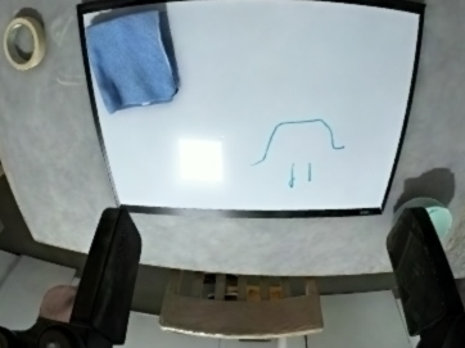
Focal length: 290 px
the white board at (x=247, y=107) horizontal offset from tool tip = Left by 0.6 cm
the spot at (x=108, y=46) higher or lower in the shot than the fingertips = Higher
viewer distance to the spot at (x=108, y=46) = 41.3 cm
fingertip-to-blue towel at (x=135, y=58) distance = 40.8 cm
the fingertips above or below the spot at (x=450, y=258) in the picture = Above
